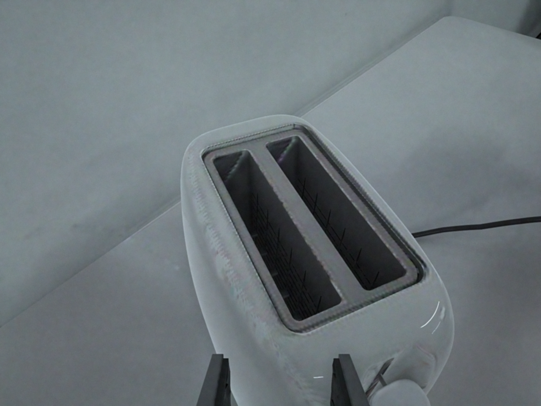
How far does the hand need to go straight ahead to be even with the black power cord? A rough figure will do. 23 cm.
how much do we translate the arm in the plane perpendicular to the gripper's axis to target pixel x=33, y=24
A rough figure will do. 17 cm to the left / 15 cm up.
Figure out the distance from the fingertips to pixel x=361, y=172. A rough figure will do. 39 cm.
